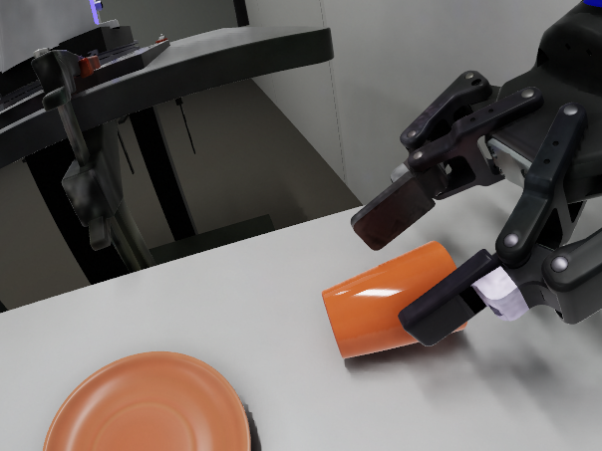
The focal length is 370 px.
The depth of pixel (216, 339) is 17 centimeters.
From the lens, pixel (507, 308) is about 10 centimeters away.
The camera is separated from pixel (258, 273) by 21 centimeters.
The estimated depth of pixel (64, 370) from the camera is 16 centimeters.
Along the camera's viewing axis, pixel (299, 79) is 188 centimeters out.
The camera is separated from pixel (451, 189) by 16 centimeters.
